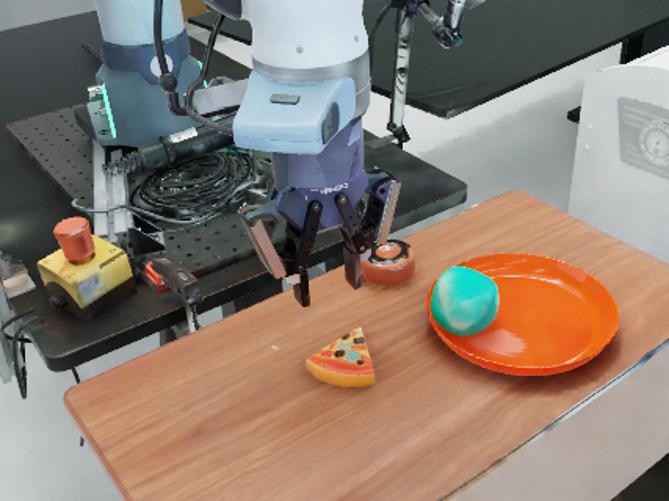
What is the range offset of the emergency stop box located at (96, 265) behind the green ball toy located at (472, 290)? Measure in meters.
0.153

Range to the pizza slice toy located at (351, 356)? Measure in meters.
0.741

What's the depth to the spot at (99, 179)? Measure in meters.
1.086

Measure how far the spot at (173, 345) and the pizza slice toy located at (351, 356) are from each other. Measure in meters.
0.181

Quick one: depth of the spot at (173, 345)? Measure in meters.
0.793

